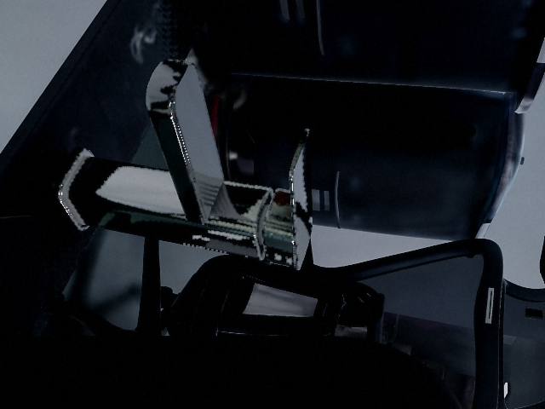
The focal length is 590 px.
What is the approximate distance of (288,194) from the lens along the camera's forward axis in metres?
0.390

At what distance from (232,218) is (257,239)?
22 mm

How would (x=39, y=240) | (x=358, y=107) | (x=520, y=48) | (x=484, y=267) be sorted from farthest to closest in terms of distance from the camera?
(x=358, y=107) > (x=520, y=48) > (x=484, y=267) > (x=39, y=240)

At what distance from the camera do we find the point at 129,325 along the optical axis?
1.773m

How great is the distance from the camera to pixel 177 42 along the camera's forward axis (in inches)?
21.92

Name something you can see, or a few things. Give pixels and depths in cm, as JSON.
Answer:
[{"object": "chrome tap", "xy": [197, 175], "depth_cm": 35.6}]

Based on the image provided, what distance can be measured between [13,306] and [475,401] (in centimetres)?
104.9

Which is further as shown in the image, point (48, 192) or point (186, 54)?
point (186, 54)

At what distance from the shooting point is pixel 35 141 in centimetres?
38.0

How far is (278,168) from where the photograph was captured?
2.066 m

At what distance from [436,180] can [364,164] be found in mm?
241

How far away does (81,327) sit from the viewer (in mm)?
1510

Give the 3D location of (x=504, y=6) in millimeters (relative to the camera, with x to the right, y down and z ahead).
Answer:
(505, -431, 1285)

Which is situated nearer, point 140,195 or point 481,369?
point 140,195

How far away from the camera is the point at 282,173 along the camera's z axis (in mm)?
2079

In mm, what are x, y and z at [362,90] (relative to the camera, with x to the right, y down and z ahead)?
(308, -390, 2026)

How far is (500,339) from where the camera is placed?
1.119 meters

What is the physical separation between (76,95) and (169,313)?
0.996 meters
